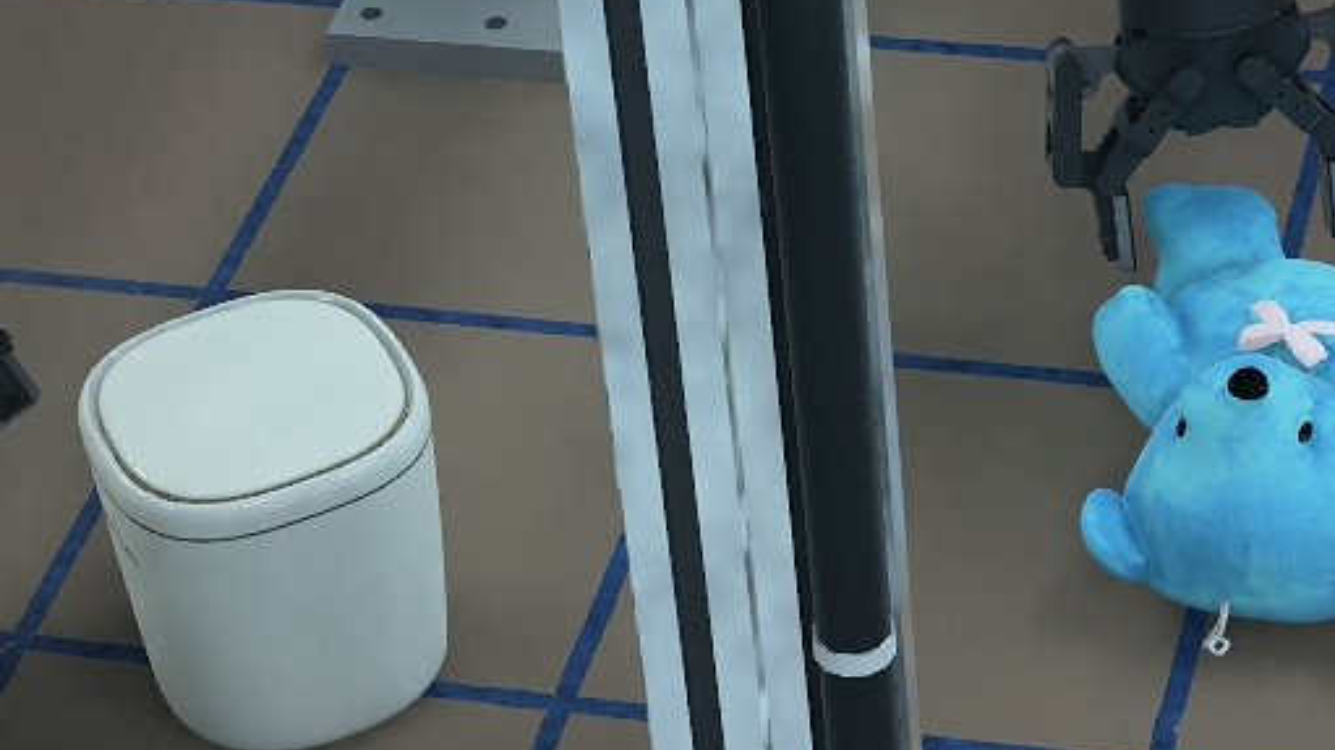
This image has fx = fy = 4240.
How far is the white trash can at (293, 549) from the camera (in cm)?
172.0
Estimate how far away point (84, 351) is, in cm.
194.3
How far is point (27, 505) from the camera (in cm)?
185.9
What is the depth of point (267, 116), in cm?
208.3
